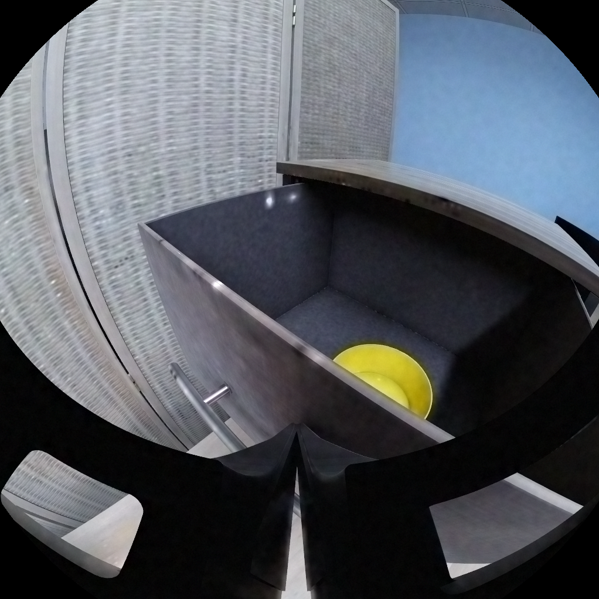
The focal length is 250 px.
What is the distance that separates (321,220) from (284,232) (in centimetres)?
7.5

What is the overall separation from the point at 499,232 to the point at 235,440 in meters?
0.25

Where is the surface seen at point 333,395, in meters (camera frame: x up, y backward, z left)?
(-0.029, -0.070, -0.010)

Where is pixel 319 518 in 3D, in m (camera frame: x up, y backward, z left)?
(-0.024, -0.020, -0.002)

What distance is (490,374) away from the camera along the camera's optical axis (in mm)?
283

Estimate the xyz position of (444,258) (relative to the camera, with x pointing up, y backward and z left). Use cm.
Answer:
(5.2, -27.8, -18.5)

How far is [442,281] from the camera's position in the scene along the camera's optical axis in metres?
0.29

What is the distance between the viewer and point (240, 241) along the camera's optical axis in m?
0.26

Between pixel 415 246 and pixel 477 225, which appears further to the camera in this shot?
pixel 415 246

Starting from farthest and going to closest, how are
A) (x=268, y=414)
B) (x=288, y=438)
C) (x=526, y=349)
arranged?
1. (x=526, y=349)
2. (x=268, y=414)
3. (x=288, y=438)

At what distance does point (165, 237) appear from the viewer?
19.4 cm

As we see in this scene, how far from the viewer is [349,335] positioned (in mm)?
354

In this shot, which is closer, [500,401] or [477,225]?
[477,225]

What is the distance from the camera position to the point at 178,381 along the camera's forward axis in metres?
0.17

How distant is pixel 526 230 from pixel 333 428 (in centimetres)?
21.8

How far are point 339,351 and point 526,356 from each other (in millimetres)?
239

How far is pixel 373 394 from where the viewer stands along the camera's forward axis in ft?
0.20

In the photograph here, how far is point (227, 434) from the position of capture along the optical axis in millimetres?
136

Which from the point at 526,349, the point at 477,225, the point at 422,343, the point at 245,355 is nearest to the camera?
the point at 245,355

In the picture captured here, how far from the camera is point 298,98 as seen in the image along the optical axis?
14.65 inches

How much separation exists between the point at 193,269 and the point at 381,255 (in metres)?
0.29

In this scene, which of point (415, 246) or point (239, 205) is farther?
point (415, 246)

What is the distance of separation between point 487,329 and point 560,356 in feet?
0.53
